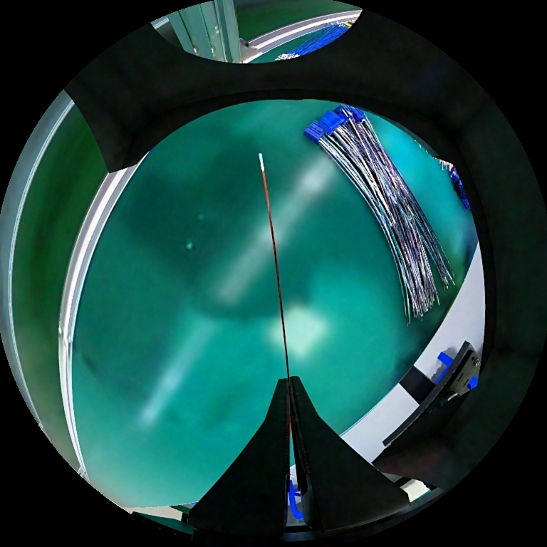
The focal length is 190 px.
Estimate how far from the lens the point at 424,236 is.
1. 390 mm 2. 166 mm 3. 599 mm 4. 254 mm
2.
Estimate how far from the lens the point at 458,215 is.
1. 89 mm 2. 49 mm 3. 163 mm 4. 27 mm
3.
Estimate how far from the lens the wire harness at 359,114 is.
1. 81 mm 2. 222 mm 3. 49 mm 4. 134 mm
4.
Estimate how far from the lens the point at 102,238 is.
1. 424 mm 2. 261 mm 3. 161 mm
3.
